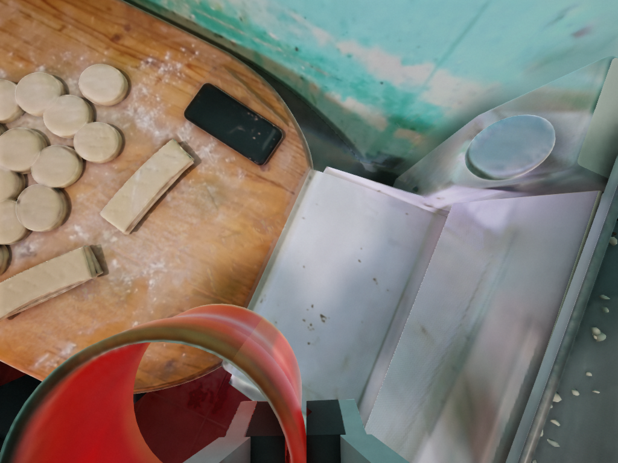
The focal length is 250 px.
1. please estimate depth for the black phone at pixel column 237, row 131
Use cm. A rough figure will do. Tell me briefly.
Roughly 42 cm.
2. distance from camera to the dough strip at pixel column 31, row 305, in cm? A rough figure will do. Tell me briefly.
Estimated at 38 cm.
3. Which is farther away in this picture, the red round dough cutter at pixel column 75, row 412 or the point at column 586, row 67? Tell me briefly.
The point at column 586, row 67 is deeper.
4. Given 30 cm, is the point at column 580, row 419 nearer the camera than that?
yep
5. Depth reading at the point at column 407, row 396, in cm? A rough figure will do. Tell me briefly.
Looks like 26 cm.
